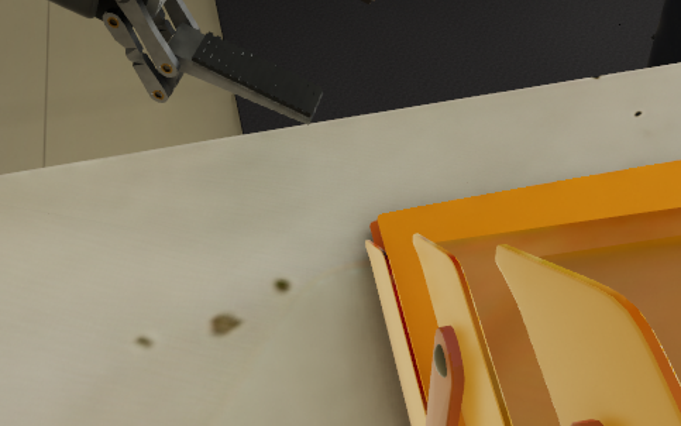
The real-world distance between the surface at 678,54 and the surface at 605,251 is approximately 0.59m.
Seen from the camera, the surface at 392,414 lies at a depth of 0.37m.
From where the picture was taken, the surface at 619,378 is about 0.12m away.
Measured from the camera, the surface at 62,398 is 0.38m away.
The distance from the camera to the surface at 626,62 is 1.66m.
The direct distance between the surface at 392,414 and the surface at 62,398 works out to 0.14m.
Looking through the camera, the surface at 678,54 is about 0.72m away.
